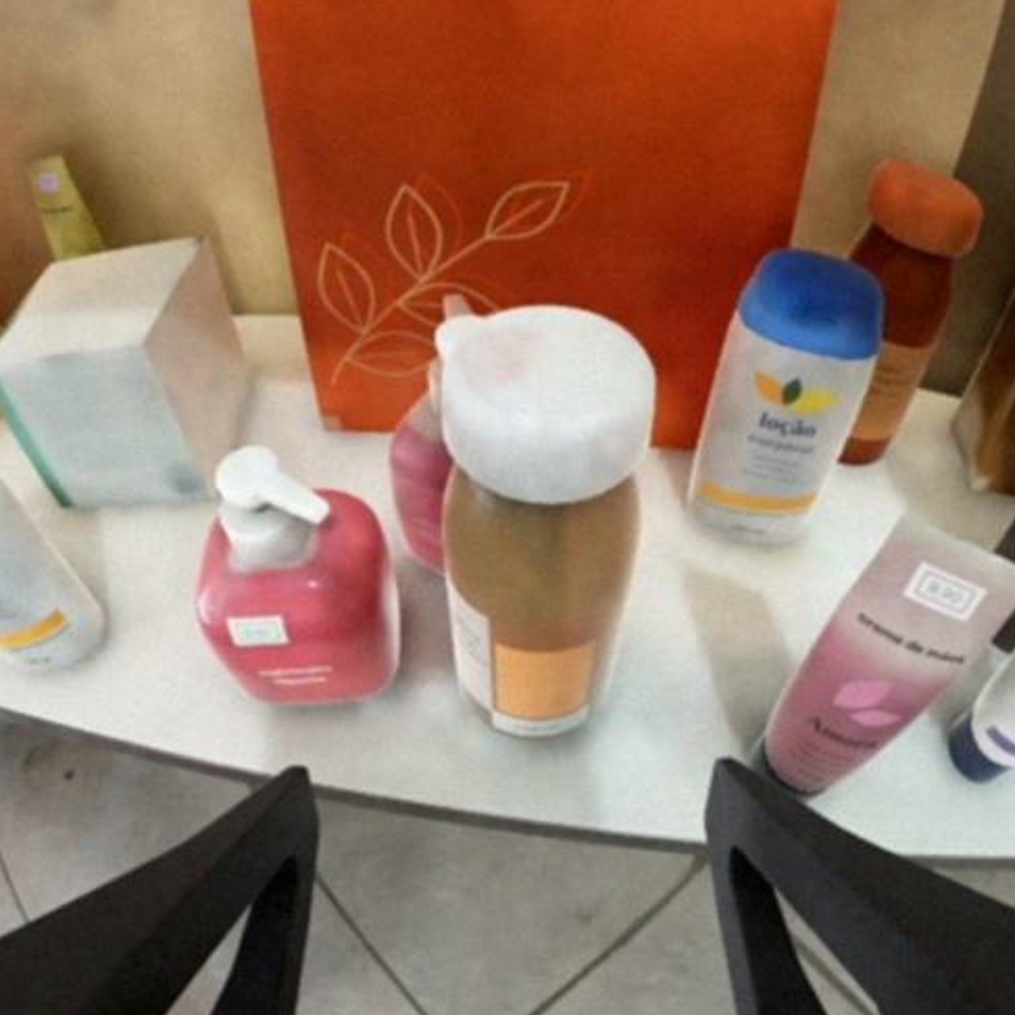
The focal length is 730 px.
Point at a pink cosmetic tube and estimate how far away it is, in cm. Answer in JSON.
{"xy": [926, 622], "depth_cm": 16.5}
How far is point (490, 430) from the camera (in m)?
0.15
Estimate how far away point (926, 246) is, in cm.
24.2
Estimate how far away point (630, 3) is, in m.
0.20
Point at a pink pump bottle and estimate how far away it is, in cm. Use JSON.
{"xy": [280, 615], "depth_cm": 23.3}
